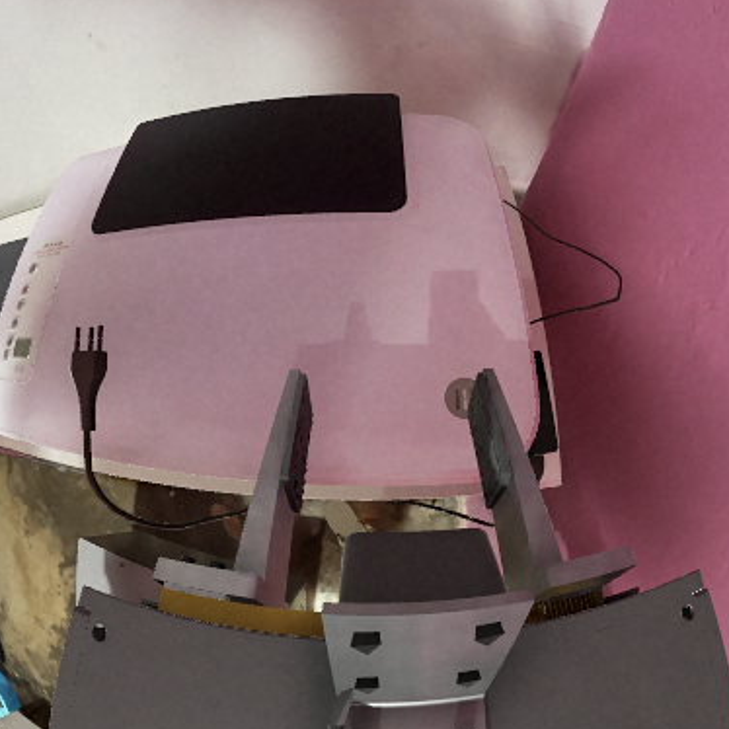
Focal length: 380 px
sensor-to-point at (492, 423) distance (mm): 115
straight-line distance the point at (427, 468) to the point at (76, 351) (mm): 219
sensor-to-point at (59, 322) distance (mm): 218
the point at (178, 264) distance from viewpoint (mm): 228
viewer distance to the point at (470, 158) (mm): 249
the point at (76, 351) range from camera (mm): 189
